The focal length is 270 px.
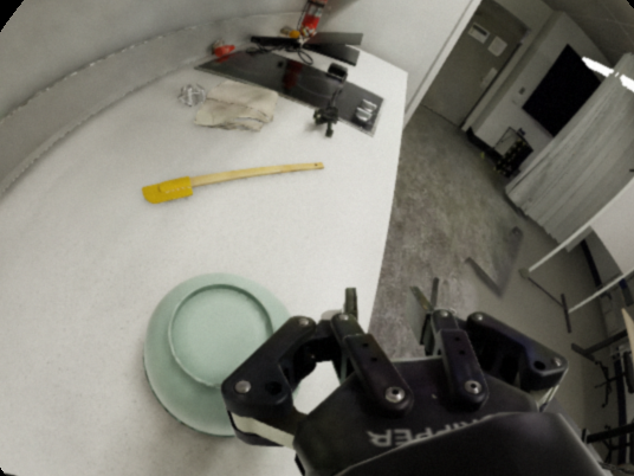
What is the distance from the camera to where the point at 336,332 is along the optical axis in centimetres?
11.1

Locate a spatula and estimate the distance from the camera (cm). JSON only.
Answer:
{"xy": [155, 193], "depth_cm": 31.2}

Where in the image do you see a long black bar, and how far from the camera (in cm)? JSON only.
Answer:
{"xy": [271, 43], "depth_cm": 79.1}

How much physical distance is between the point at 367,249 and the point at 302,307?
135mm

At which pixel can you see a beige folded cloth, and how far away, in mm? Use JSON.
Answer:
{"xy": [224, 114], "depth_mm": 440}

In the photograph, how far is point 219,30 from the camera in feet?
1.982

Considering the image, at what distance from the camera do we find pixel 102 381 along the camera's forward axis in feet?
0.578

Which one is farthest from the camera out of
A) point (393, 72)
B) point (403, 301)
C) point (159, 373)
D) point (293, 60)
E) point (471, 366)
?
point (403, 301)

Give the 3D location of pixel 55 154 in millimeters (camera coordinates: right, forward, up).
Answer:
(-447, 290, 148)

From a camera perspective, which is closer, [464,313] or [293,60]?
[293,60]

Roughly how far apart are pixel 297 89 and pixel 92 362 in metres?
0.675

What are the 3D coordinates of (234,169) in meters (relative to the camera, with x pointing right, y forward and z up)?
(-0.124, 0.387, 0.103)

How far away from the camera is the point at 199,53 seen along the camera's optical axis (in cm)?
59.7

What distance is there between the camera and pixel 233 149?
16.23 inches

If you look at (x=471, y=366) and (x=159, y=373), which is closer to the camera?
(x=471, y=366)

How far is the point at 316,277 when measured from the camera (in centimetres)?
32.5

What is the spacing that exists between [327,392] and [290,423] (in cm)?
20.5

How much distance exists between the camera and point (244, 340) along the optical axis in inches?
6.99

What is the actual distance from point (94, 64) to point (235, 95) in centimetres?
30.8

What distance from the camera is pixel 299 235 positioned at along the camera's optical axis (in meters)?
0.354
